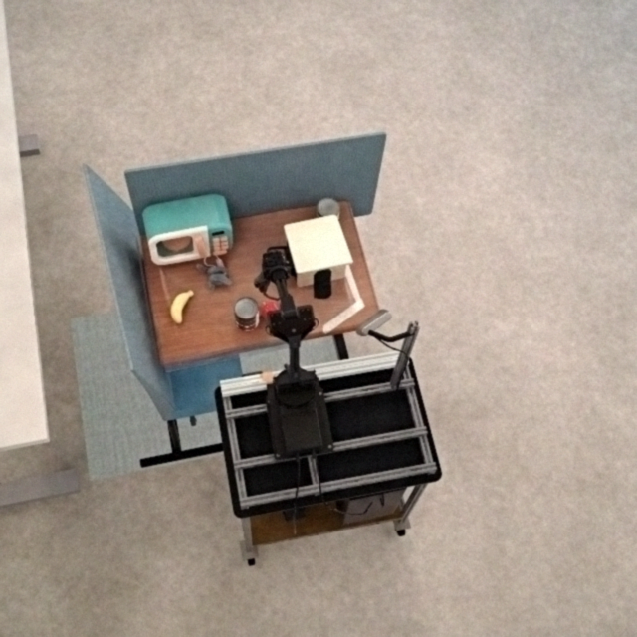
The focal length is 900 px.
**Check if the spot at pixel <33, 424> is closer to camera than the spot at pixel <564, 454>. True or false?**
True.

**What's the length of the vector from the spot at pixel <394, 27> to the cream wooden box at <326, 255> in meters? Number only.**
1.72

**Which of the cream wooden box at <326, 255> and the spot at pixel <630, 262> is at the front, depth-wise?**
cream wooden box at <326, 255>

**Find which of the spot at pixel <306, 298> and the spot at pixel <394, 27> lies farther from the camera.**
spot at pixel <394, 27>

**Camera distance of the spot at pixel <557, 347> in meters? Number only.**
3.11

**How much distance separates the camera from the spot at pixel <382, 306> in meters? Number only.**
3.15

**What's the distance between the spot at pixel <33, 424> and the spot at pixel <630, 262> in meters? Number only.**
2.18

